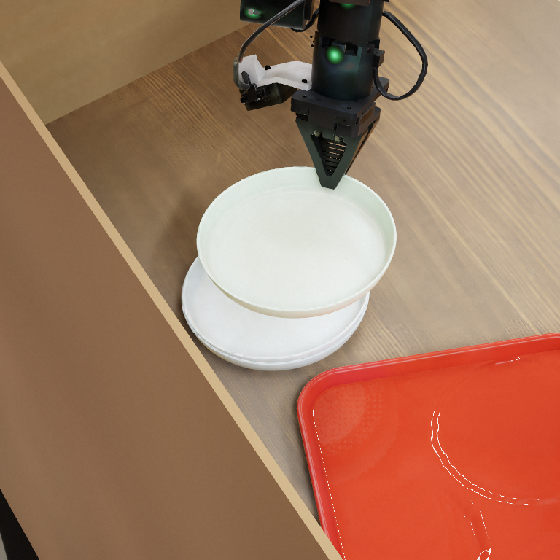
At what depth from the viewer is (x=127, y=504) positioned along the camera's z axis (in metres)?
1.259

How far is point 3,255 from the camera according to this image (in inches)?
51.33

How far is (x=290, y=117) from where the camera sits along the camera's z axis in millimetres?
2140

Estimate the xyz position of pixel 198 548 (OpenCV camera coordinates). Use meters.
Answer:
(-0.045, 0.149, 1.105)

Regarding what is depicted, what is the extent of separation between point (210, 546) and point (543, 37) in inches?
49.19

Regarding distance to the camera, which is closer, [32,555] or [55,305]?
[55,305]

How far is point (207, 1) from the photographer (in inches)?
86.21

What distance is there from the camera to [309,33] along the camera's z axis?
2.231 metres

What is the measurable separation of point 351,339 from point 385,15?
32.2cm

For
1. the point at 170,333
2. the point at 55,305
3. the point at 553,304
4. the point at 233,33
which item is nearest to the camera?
the point at 170,333

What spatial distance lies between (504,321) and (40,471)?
55.7 cm

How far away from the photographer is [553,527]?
1757mm

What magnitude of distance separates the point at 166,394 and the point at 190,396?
0.050m

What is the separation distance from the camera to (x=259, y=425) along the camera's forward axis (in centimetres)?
186.0

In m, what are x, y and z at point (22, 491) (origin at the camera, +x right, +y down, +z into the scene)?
(-0.222, 0.182, 1.716)

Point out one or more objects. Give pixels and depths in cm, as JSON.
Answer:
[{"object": "white plate", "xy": [284, 367], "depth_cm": 188.5}]

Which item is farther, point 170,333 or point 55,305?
point 55,305

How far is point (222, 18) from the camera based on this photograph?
221.8 cm
